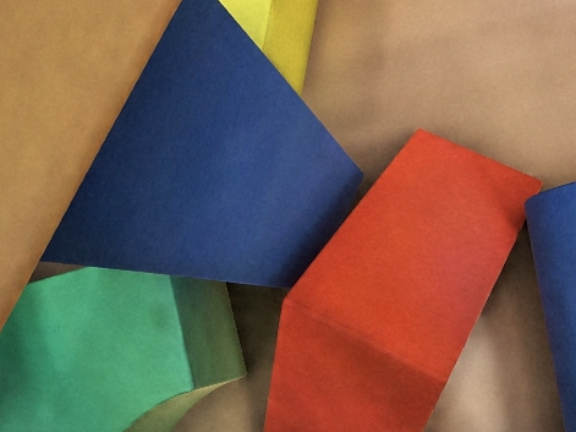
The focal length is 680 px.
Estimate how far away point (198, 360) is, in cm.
16.5
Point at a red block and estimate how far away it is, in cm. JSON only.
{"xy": [347, 335], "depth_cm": 13.7}
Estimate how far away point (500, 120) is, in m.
0.186
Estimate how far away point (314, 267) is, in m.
0.147
